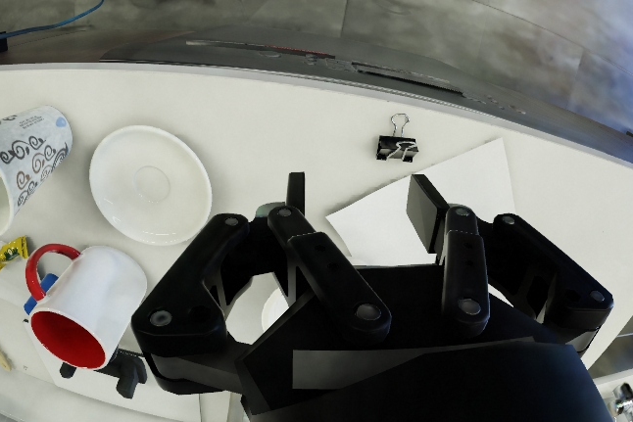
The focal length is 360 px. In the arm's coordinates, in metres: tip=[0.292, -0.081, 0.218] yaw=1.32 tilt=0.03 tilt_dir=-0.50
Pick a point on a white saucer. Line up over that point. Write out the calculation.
White saucer: at (170, 200)
Spot straight below the gripper: (334, 114)
Offset right in the image ≈ -0.148 m
Offset up in the image ≈ -0.077 m
Image right, in the arm's axes = (cos(yaw), sin(yaw)) = (cos(1.32), sin(1.32)) = (0.248, 0.969)
Image up, in the arm's axes = (-sin(yaw), cos(yaw)) = (-0.969, 0.248)
Move = offset right × image right + offset up × image up = -0.148 × (0.248, 0.969) + (-0.077) × (-0.969, 0.248) = (0.038, -0.163) m
Target = tip + move = (0.292, -0.081) + (0.038, -0.163) = (0.330, -0.244) m
Distance to move = √(0.038² + (-0.163)²) = 0.167 m
Lined up already (within 0.02 m)? 0.167 ≥ 0.02, so no
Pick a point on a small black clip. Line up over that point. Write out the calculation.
Small black clip: at (404, 148)
Spot straight below the gripper: (334, 114)
Offset right in the image ≈ 0.057 m
Offset up in the image ≈ -0.022 m
Image right, in the arm's axes = (cos(yaw), sin(yaw)) = (cos(1.32), sin(1.32)) = (0.248, 0.969)
Image up, in the arm's axes = (-sin(yaw), cos(yaw)) = (-0.969, 0.248)
Move = offset right × image right + offset up × image up = 0.057 × (0.248, 0.969) + (-0.022) × (-0.969, 0.248) = (0.035, 0.050) m
Target = tip + move = (0.292, -0.081) + (0.035, 0.050) = (0.327, -0.031) m
Distance to move = √(0.035² + 0.050²) = 0.061 m
Lined up already (within 0.02 m)? 0.061 ≥ 0.02, so no
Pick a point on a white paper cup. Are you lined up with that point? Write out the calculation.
White paper cup: at (8, 149)
Spot straight below the gripper: (334, 114)
Offset right in the image ≈ -0.241 m
Offset up in the image ≈ 0.014 m, after correcting for the viewing angle (in raw pixels, the point is below the landing spot)
Image right, in the arm's axes = (cos(yaw), sin(yaw)) = (cos(1.32), sin(1.32)) = (0.248, 0.969)
Image up, in the arm's axes = (-sin(yaw), cos(yaw)) = (-0.969, 0.248)
Move = offset right × image right + offset up × image up = -0.241 × (0.248, 0.969) + 0.014 × (-0.969, 0.248) = (-0.073, -0.230) m
Target = tip + move = (0.292, -0.081) + (-0.073, -0.230) = (0.219, -0.311) m
Distance to move = √((-0.073)² + (-0.230)²) = 0.241 m
Lined up (within 0.02 m)? 0.241 ≥ 0.02, so no
